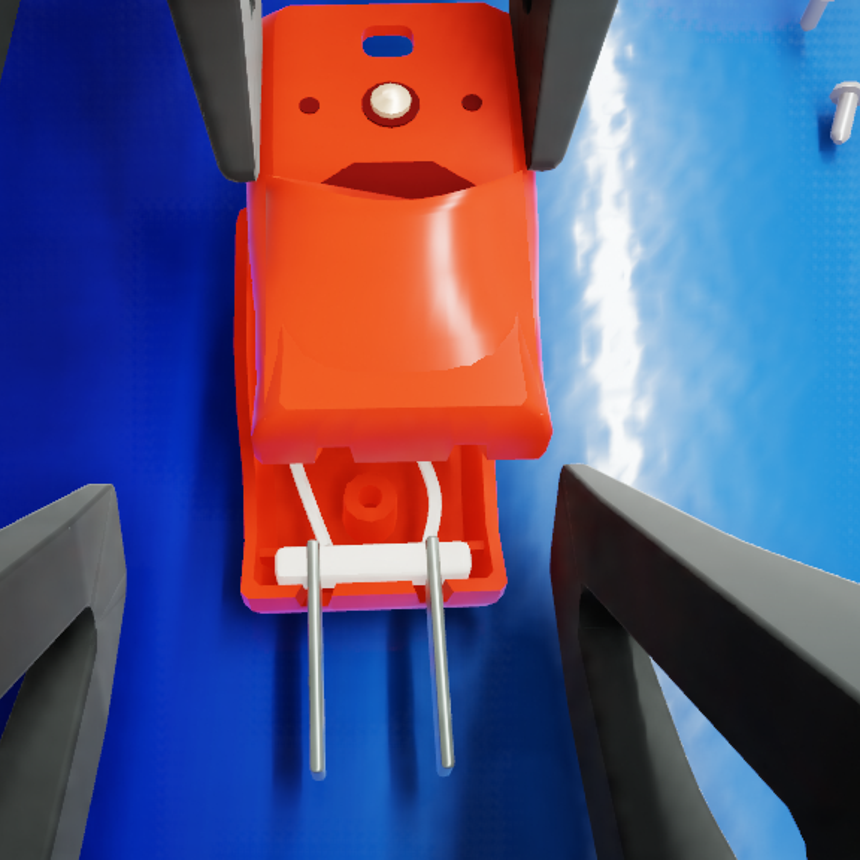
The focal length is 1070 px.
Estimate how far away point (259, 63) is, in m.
0.112
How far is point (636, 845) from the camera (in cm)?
9.3
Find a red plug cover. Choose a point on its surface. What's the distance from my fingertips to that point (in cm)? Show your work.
Where the fingertips would meet: at (336, 525), depth ≈ 11.9 cm
Red plug cover: at (339, 218), depth ≈ 10.1 cm
Forward = object depth - fingertip depth = 10.1 - 11.9 = -1.8 cm
Right of the fingertips ≈ 0.1 cm
Down from the fingertips ≈ -3.1 cm
Distance = sqrt(forward^2 + right^2 + down^2) = sqrt((-1.8)^2 + 0.1^2 + (-3.1)^2) = 3.6 cm
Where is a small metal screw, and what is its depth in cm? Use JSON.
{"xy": [857, 94], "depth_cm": 15.2}
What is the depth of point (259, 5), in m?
0.113
